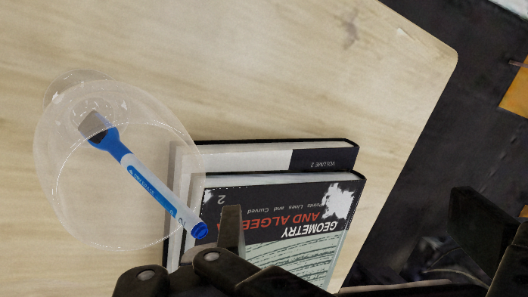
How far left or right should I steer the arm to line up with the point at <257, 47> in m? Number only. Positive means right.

-0.034

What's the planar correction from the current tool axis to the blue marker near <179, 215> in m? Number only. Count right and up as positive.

(-0.080, -0.025)

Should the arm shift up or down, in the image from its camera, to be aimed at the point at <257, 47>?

up

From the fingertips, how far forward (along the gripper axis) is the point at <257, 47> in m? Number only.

0.217

